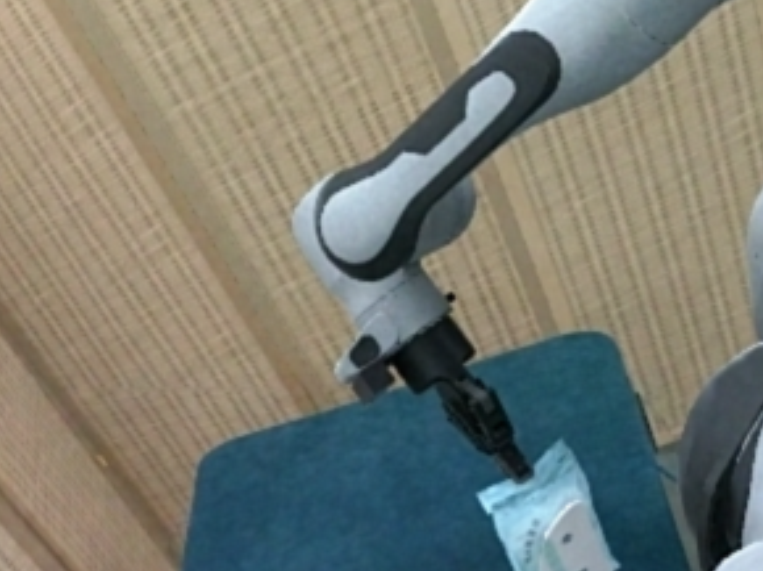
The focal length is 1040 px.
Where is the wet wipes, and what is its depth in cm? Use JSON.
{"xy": [538, 530], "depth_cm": 99.0}
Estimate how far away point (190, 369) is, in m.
2.096
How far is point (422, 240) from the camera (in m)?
0.905
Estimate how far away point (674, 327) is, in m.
2.072
